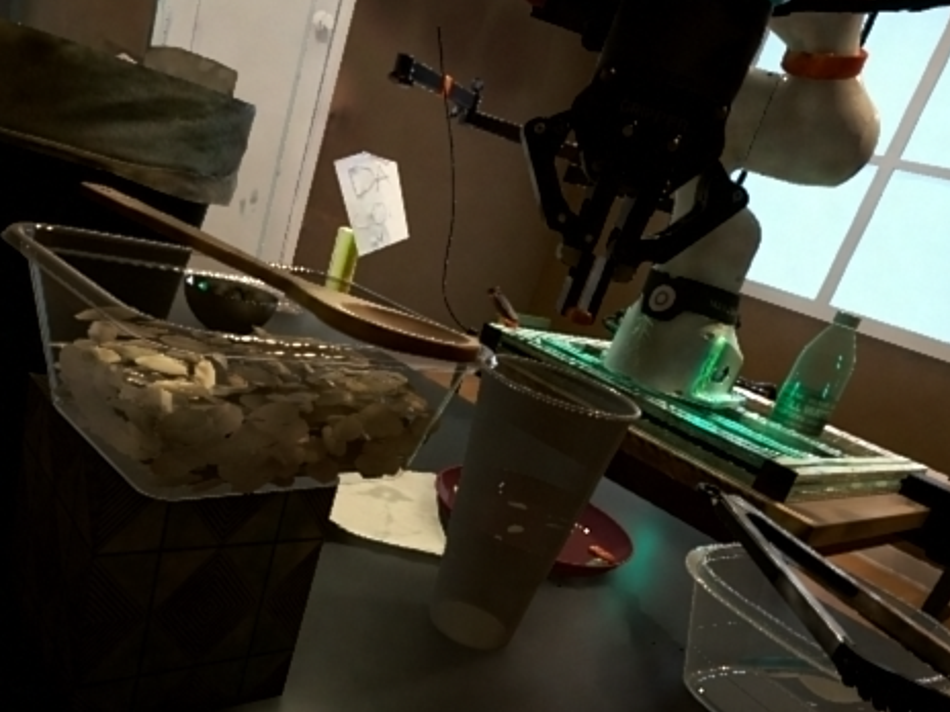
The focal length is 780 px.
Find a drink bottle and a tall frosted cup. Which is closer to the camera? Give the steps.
Drink bottle: at (824, 379), depth ≈ 94.3 cm
Tall frosted cup: at (557, 455), depth ≈ 43.2 cm
Compare the depths: 43.2 < 94.3
Closer to the camera: tall frosted cup
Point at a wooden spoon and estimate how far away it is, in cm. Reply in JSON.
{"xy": [414, 340], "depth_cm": 26.8}
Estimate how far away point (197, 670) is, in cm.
36.3
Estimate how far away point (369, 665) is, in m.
0.454
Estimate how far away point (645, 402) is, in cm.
96.9
